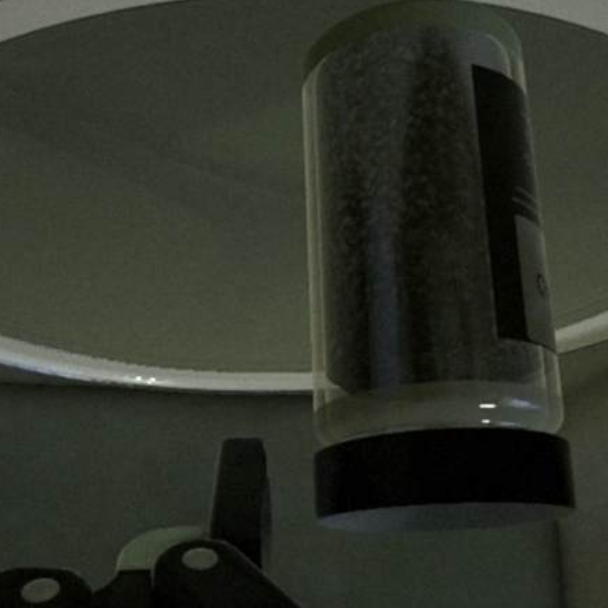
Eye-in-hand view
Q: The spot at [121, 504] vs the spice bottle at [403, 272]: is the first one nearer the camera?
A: nope
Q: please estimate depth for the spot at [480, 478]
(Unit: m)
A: 0.145 m
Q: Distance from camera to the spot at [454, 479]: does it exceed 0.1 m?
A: yep
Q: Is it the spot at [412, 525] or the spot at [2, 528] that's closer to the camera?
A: the spot at [412, 525]
